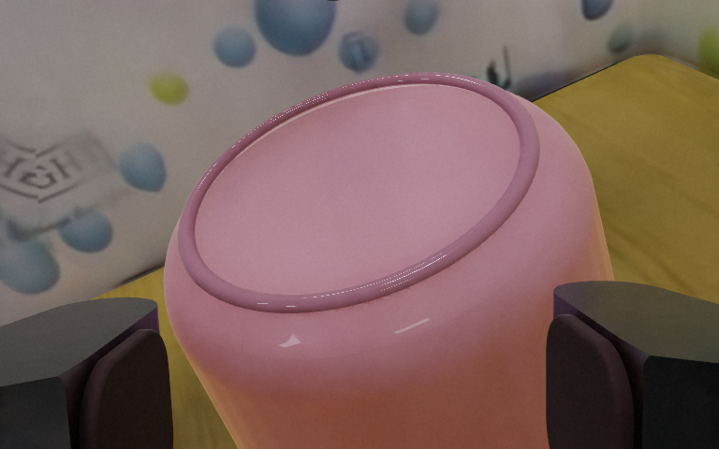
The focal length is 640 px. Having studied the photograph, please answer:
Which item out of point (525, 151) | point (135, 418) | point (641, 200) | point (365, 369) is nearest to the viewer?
point (135, 418)

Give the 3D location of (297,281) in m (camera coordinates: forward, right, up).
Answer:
(0.194, -0.019, -0.017)

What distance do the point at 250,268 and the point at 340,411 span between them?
5.4 centimetres

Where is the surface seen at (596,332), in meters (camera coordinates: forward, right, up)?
(0.099, 0.037, -0.017)

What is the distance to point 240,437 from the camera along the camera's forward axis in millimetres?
225

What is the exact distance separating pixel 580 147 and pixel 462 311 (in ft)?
1.15

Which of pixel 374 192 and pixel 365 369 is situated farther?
pixel 374 192

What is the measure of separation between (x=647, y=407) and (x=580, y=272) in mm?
114

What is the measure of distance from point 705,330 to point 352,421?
4.46 inches

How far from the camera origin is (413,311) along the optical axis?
17.5cm

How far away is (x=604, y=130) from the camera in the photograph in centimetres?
49.2

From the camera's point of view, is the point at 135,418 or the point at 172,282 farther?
the point at 172,282

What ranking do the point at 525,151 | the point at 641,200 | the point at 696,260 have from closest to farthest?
the point at 525,151
the point at 696,260
the point at 641,200

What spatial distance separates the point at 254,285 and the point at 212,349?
0.91 inches

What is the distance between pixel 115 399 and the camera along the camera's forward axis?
94mm

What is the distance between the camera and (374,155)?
0.771 feet

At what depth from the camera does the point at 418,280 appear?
17.6 centimetres

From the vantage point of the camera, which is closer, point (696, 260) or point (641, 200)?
point (696, 260)

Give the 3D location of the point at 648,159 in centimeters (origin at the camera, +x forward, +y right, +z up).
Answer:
(45.2, 20.4, 4.6)

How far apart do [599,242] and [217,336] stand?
0.413ft

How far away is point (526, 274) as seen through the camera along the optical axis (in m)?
0.18

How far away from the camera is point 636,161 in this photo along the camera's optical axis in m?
0.45

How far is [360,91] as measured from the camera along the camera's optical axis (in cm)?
27.4
